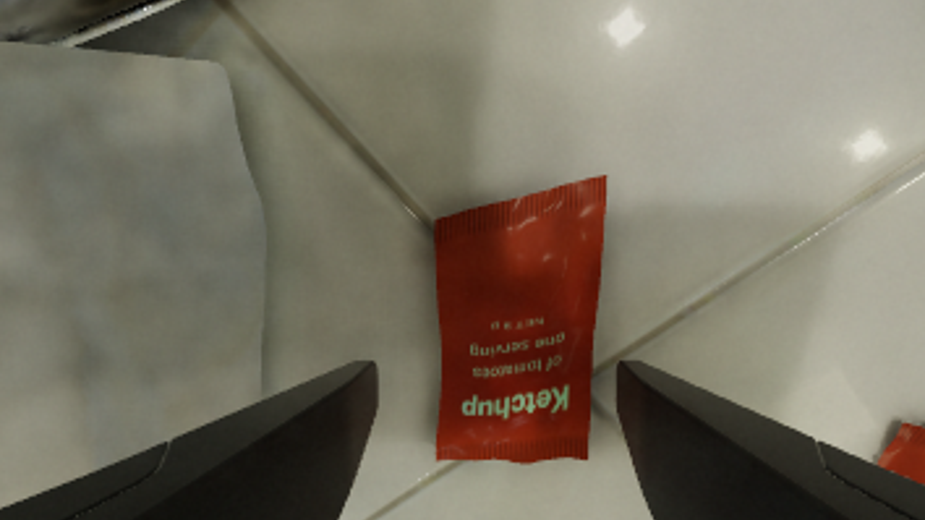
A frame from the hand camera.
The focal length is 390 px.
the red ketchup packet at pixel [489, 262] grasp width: 1.4 inches
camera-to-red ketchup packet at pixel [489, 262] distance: 3.2 inches
